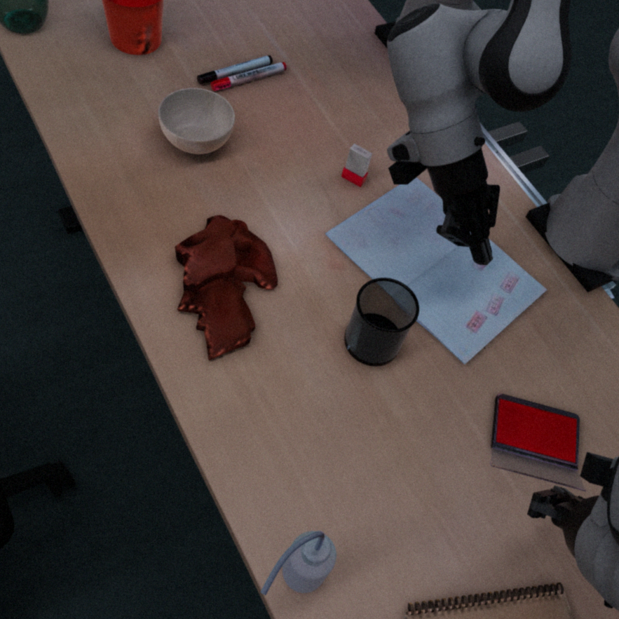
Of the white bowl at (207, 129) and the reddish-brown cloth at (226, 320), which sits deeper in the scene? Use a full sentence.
Of the white bowl at (207, 129) and the reddish-brown cloth at (226, 320), the more remote from the camera is the white bowl.

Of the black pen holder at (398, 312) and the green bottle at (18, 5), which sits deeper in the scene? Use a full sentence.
Of the black pen holder at (398, 312) and the green bottle at (18, 5), the more remote from the camera is the green bottle.

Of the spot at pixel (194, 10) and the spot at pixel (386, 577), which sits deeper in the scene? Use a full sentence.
Of the spot at pixel (194, 10) and the spot at pixel (386, 577), the more remote from the camera is the spot at pixel (194, 10).

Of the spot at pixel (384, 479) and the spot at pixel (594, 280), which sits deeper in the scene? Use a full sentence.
Of the spot at pixel (384, 479) and the spot at pixel (594, 280), the more remote from the camera is the spot at pixel (594, 280).

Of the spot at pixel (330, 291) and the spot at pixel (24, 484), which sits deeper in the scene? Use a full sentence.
Of the spot at pixel (330, 291) and the spot at pixel (24, 484), the more remote from the camera is the spot at pixel (24, 484).

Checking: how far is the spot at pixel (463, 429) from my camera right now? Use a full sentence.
The z-distance from the camera to the spot at pixel (463, 429) is 38.0 inches.

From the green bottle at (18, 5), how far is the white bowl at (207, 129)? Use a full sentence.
The white bowl at (207, 129) lies at a distance from the green bottle at (18, 5) of about 14.1 inches.

